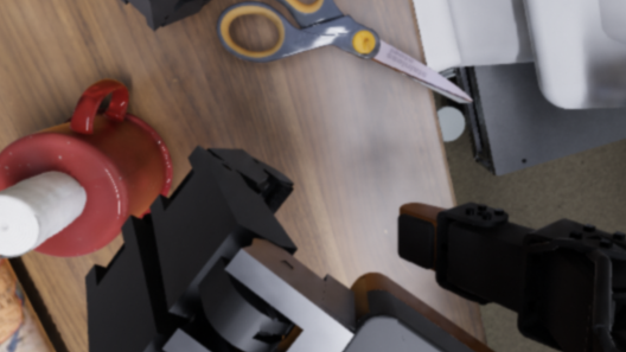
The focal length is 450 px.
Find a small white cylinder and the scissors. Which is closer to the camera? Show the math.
Small white cylinder: pixel (23, 222), depth ~ 22.7 cm
Scissors: pixel (320, 18), depth ~ 32.4 cm
Comparison: 22.7 < 32.4
Closer to the camera: small white cylinder
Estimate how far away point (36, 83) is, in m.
0.332
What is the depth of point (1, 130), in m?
0.338
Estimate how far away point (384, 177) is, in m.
0.376
